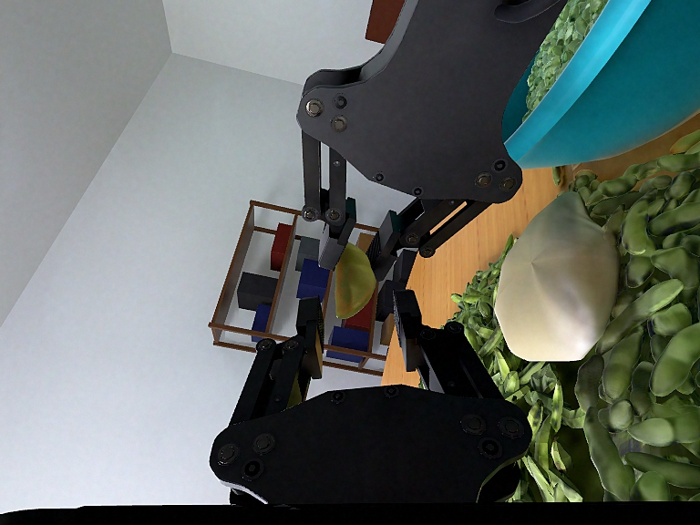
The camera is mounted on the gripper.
Measured from the camera, the farther of the spot at (x=596, y=282) and the spot at (x=556, y=151) is the spot at (x=556, y=151).
The spot at (x=240, y=412) sits 13.0 cm from the camera.
Seen from the camera, of the spot at (x=696, y=49) and the spot at (x=547, y=485) the further one is the spot at (x=547, y=485).
The distance between the lens and the spot at (x=613, y=334) is 23.1 cm.
Measured from the camera, the spot at (x=663, y=62) is 22.2 cm away.
Taking depth into account, the spot at (x=547, y=485) and the spot at (x=663, y=62) are 25.3 cm apart.
